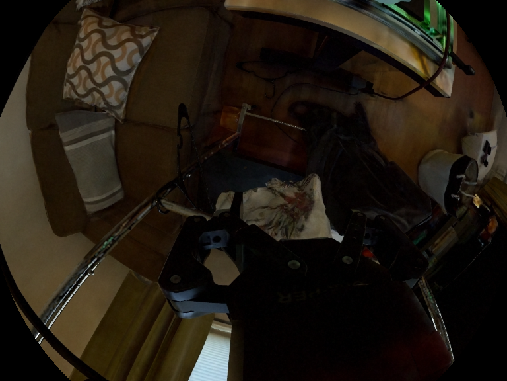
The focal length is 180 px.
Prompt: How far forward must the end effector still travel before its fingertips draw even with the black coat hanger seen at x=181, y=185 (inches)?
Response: 9.6 in from the fingertips.

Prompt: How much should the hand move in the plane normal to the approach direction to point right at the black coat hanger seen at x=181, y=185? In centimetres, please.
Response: Shift 21.0 cm to the left and 8.5 cm down.

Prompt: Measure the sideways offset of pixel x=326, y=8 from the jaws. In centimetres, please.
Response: Just about 12.5 cm to the right.

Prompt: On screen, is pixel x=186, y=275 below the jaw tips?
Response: Yes.

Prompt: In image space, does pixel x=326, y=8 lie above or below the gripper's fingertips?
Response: In the photo, pixel x=326, y=8 is above the gripper's fingertips.

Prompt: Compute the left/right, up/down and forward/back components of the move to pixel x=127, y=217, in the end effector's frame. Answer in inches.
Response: Measured from the fingertips in the end effector's frame, pixel x=127, y=217 lies 10.1 in to the left, 3.1 in down and 3.0 in forward.

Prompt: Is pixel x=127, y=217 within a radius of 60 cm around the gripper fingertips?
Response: Yes

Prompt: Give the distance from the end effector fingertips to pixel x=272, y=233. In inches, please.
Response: Something like 7.0 in.

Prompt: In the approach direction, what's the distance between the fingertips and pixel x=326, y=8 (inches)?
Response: Approximately 8.2 in.

